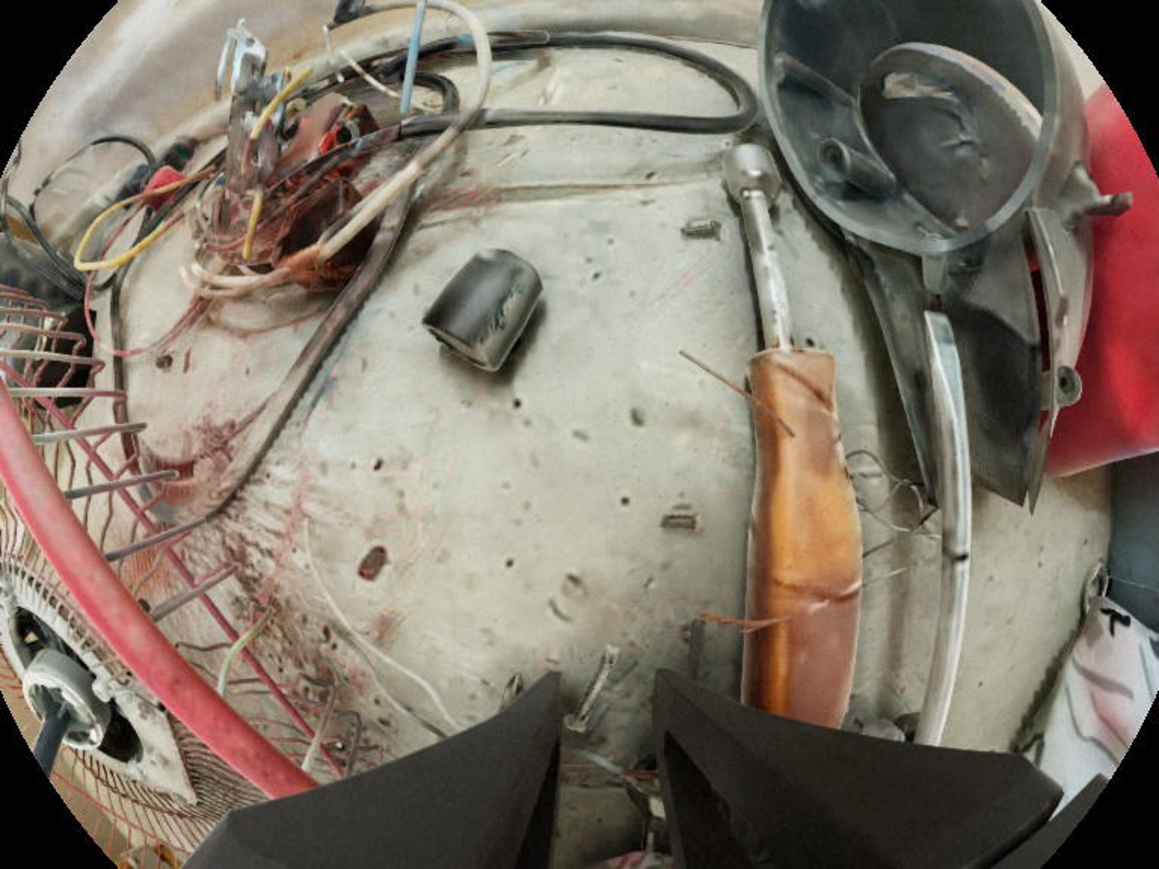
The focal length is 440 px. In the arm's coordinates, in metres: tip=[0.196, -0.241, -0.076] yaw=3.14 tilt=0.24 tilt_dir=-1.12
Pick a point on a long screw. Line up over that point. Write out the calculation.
Long screw: pixel (605, 661)
Where the gripper would land: (609, 677)
Gap right in the picture ≈ -0.001 m
Gap up in the picture ≈ 0.006 m
Picture right, in the arm's axes = (cos(yaw), sin(yaw)) = (cos(3.14), sin(3.14)) = (-1.000, 0.002)
Picture up, in the arm's axes = (-sin(yaw), cos(yaw)) = (-0.002, -1.000)
Move = gap right × picture right + gap up × picture up = -0.001 × (-1.000, 0.002) + 0.006 × (-0.002, -1.000) = (0.001, -0.006) m
New position = tip + move = (0.196, -0.241) + (0.001, -0.006) = (0.197, -0.247) m
Distance to move = √(0.001² + (-0.006)²) = 0.006 m
Lined up already (within 0.02 m)? 0.006 < 0.02, so yes
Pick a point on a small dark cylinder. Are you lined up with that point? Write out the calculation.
Small dark cylinder: pixel (486, 334)
Where the gripper would land: (609, 677)
Gap right in the picture ≈ -0.025 m
Gap up in the picture ≈ 0.079 m
Picture right, in the arm's axes = (cos(yaw), sin(yaw)) = (cos(3.14), sin(3.14)) = (-1.000, 0.002)
Picture up, in the arm's axes = (-sin(yaw), cos(yaw)) = (-0.002, -1.000)
Move = gap right × picture right + gap up × picture up = -0.025 × (-1.000, 0.002) + 0.079 × (-0.002, -1.000) = (0.025, -0.079) m
New position = tip + move = (0.196, -0.241) + (0.025, -0.079) = (0.221, -0.320) m
Distance to move = √(0.025² + (-0.079)²) = 0.083 m
Lined up (within 0.02 m)? 0.083 ≥ 0.02, so no
